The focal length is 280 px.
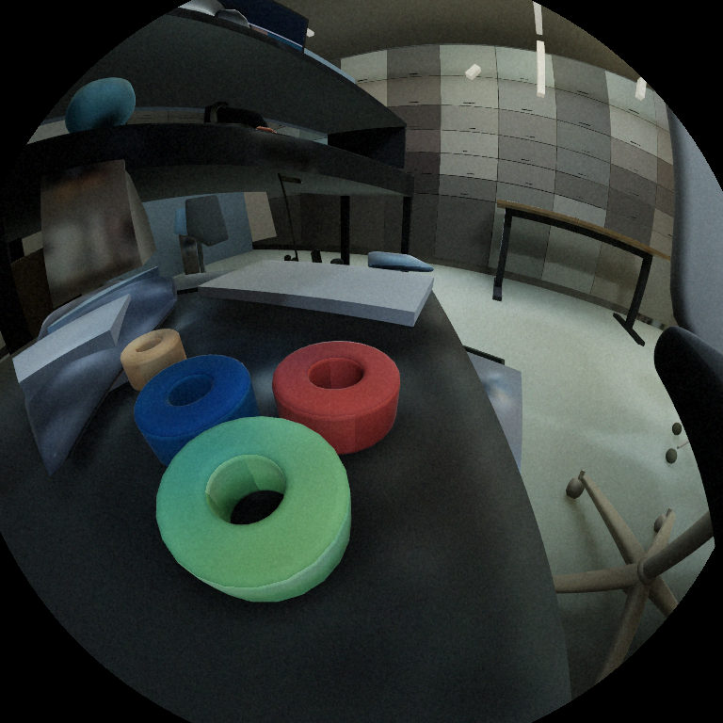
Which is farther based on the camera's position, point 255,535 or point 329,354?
point 329,354

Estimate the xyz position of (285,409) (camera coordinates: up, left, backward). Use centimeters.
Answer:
(-1.2, 1.8, -6.3)

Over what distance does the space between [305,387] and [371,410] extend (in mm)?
17

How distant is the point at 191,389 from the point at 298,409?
0.125 feet

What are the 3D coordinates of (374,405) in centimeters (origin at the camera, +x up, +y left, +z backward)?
(-1.0, -0.3, -6.2)

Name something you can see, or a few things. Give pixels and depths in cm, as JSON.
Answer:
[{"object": "red toy ring", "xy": [359, 412], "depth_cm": 6.0}, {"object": "green toy ring", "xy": [267, 556], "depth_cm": 3.1}]

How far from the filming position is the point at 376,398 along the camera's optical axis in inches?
2.49

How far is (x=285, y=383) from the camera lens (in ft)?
0.221

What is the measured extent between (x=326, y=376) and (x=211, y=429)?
0.126 feet

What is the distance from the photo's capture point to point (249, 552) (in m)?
0.031

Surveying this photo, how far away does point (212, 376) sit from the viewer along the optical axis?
69 millimetres

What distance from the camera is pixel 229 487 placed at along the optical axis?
49mm

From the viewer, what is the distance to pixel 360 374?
78 millimetres

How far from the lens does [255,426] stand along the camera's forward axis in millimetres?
54

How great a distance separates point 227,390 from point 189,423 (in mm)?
13

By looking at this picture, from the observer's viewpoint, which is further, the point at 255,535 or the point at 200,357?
the point at 200,357

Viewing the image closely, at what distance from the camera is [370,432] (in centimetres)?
6.5
